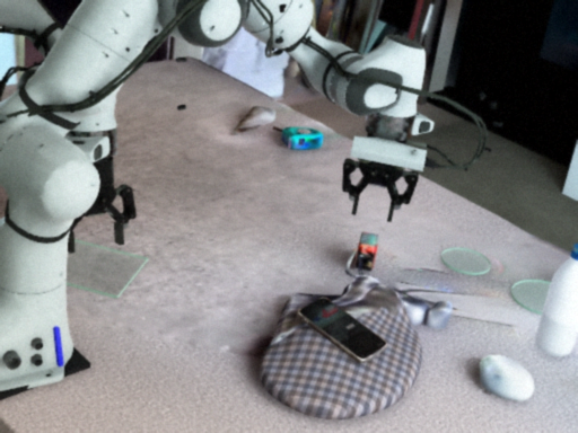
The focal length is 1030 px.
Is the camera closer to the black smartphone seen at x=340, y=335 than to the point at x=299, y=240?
yes
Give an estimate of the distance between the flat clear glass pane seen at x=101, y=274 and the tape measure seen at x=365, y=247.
0.50m
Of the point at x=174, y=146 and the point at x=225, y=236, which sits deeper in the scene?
the point at x=174, y=146
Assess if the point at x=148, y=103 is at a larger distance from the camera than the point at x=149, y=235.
yes
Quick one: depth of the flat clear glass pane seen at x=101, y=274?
1.85m
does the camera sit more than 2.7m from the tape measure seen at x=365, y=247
no
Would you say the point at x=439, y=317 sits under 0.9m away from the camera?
no
